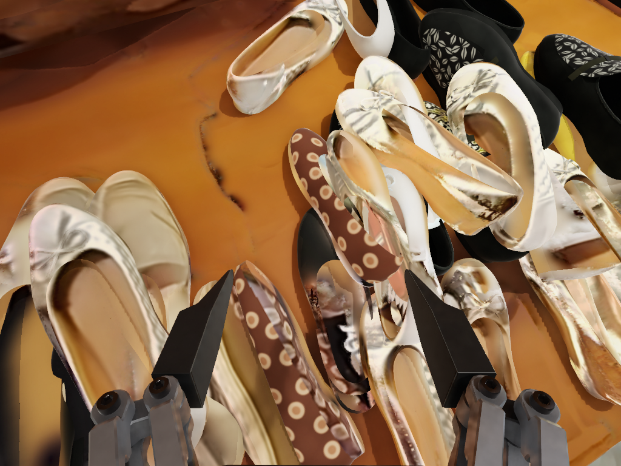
Q: Tell me how far into the scene the brown patterned flat shoe at pixel (285, 345) sits, measured from the camera.
A: 30.8 centimetres.
Q: Give the range difference of the white flat at pixel (274, 60) relative to the surface at (410, 241).
A: 13.1 centimetres.
Q: How far is the brown patterned flat shoe at pixel (285, 345) from the surface at (394, 149)?
A: 22.8 centimetres.
Q: In this photo, does the surface at (589, 60) lie less than 20 centimetres from the point the shot was taken from? Return a boolean.
A: False
